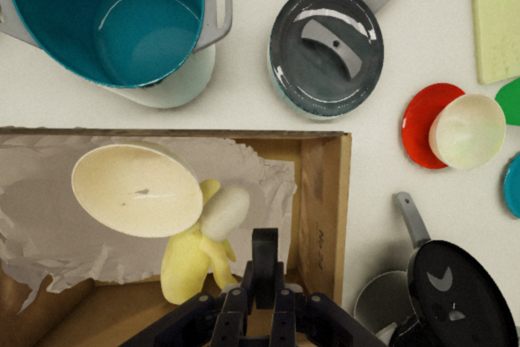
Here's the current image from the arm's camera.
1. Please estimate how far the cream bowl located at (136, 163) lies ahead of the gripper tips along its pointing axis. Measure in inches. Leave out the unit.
0.6
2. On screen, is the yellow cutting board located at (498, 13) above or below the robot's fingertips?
above
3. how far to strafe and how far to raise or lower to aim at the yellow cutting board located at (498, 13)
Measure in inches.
10.3 right, 9.6 up
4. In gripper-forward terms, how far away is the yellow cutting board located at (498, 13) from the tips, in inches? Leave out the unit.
5.6
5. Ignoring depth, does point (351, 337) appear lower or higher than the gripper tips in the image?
lower
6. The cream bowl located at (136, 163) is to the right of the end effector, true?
no
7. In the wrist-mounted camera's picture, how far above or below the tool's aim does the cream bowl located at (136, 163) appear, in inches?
3.4 up
